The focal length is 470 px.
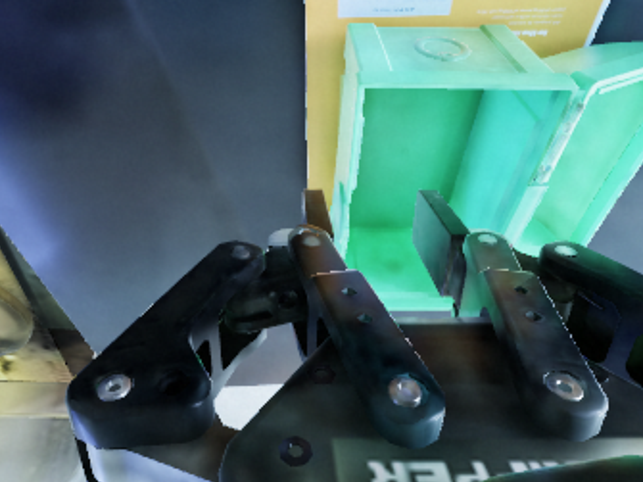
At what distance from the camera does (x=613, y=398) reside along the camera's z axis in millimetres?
86

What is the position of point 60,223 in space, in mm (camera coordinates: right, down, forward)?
(-169, -12, 294)

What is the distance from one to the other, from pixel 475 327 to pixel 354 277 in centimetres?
2.7

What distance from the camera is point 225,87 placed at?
228 millimetres

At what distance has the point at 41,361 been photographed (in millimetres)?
1234

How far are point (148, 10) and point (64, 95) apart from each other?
66 mm

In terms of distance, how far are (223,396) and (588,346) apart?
0.539 metres

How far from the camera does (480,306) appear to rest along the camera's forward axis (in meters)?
0.110

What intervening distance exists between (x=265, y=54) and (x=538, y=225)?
19.6cm

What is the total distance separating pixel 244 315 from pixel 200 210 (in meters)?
0.181

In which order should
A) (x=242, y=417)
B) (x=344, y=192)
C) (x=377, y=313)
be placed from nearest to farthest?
(x=377, y=313)
(x=344, y=192)
(x=242, y=417)

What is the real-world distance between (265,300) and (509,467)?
0.222 ft

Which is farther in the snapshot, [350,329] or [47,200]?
[47,200]

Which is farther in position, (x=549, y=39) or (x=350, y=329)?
(x=549, y=39)

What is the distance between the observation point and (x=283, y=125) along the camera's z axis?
0.248 meters

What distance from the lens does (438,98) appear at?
0.227m

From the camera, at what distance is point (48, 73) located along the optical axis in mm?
216

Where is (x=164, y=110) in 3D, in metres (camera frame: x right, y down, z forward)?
(-0.083, -0.068, 0.236)

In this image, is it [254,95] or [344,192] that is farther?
[254,95]

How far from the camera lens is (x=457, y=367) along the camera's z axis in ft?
0.297

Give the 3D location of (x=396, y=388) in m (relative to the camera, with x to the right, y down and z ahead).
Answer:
(0.011, 0.022, 0.075)

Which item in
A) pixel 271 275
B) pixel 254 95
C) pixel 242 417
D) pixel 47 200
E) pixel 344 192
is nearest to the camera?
pixel 271 275

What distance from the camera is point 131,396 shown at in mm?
77
